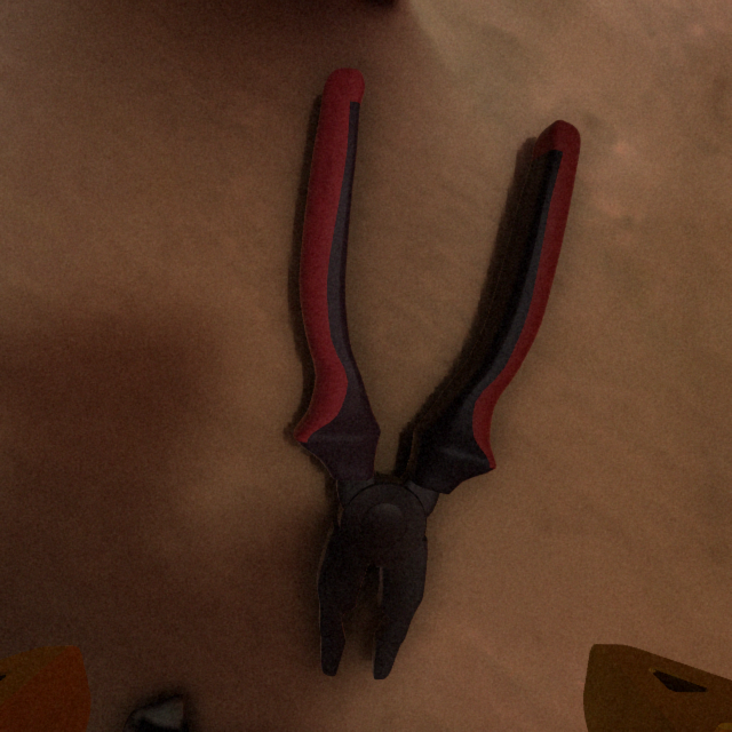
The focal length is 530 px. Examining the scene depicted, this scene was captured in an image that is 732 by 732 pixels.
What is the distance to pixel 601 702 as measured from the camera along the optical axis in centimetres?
7.6

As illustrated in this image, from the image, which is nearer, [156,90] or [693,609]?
[156,90]

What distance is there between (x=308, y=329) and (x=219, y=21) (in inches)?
3.89

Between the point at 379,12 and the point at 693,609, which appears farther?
the point at 693,609

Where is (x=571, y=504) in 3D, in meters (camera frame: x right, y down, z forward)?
(0.075, 0.051, 0.192)

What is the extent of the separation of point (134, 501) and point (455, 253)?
134mm

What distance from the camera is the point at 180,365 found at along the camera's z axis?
0.555 feet

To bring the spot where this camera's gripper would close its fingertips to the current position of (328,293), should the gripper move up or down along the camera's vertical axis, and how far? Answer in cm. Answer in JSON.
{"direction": "up", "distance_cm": 6.6}

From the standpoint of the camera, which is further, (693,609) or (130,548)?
(693,609)

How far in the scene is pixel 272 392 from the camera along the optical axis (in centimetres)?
17.4

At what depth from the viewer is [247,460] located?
6.89 inches

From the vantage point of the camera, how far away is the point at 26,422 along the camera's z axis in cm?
16.5

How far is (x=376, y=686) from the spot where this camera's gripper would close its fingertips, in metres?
0.13

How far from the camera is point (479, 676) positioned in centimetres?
19.4

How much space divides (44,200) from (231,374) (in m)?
0.08

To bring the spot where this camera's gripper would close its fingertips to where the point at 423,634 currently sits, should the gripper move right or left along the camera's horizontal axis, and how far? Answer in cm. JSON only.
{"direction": "right", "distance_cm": 2.5}

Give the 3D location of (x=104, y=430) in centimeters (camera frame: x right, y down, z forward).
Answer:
(-8.3, 2.1, 16.8)

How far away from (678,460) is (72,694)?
200mm

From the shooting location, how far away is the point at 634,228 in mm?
185

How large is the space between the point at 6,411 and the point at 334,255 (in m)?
0.11

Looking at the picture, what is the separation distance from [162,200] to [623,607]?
8.59 inches

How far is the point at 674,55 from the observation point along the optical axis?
0.594ft

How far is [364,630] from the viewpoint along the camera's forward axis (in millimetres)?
186

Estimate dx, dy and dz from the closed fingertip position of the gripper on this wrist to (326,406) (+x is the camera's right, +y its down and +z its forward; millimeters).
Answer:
(-7, -33, 76)

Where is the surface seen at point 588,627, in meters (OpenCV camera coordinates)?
(0.084, 0.098, 0.198)
